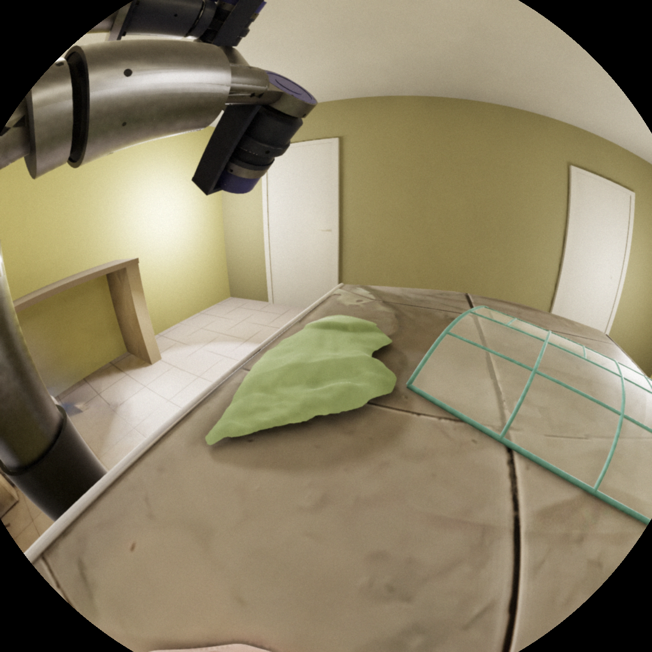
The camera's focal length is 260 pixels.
the green cloth at (339, 378) distance from lens (centimetres) ... 21.8
the teal grid panel at (509, 378) distance from viewpoint (centimetres) ... 18.2
depth reading for point (322, 364) (centimetres) ... 22.9
